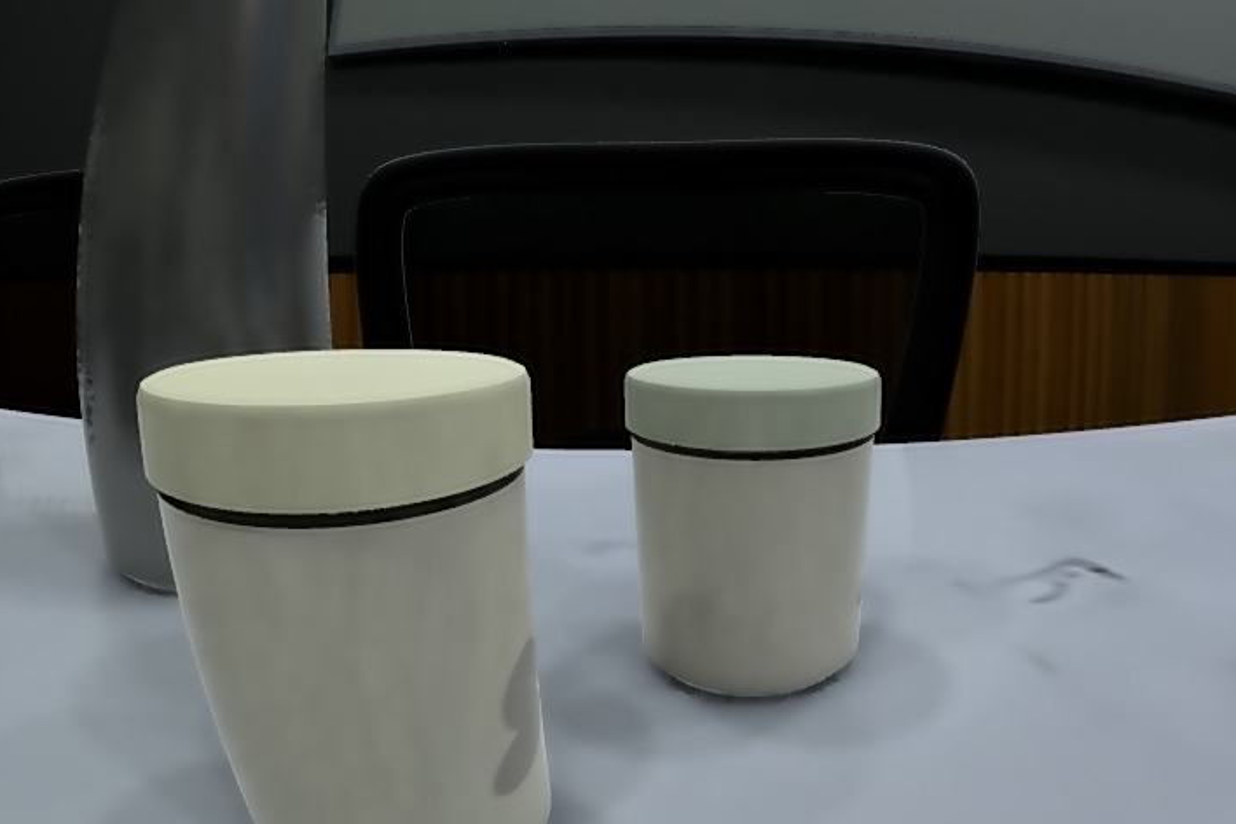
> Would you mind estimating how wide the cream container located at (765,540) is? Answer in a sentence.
My estimate is 4.5 centimeters.
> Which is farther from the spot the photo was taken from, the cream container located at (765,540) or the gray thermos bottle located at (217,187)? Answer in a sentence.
That's the gray thermos bottle.
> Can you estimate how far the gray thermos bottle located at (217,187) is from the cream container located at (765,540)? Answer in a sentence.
They're about 15.4 centimeters apart.
